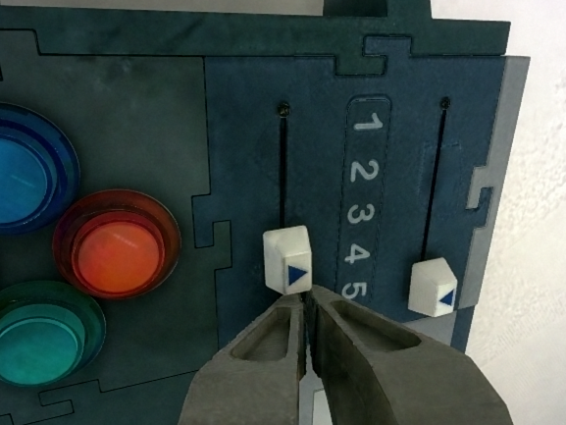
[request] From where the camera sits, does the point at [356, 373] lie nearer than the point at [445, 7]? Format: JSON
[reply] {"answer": true}
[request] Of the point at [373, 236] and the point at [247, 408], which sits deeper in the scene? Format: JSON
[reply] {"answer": "point at [373, 236]"}
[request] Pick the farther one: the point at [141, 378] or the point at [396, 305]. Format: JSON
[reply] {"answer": "point at [396, 305]"}
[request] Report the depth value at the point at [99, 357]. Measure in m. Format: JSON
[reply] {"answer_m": 0.134}
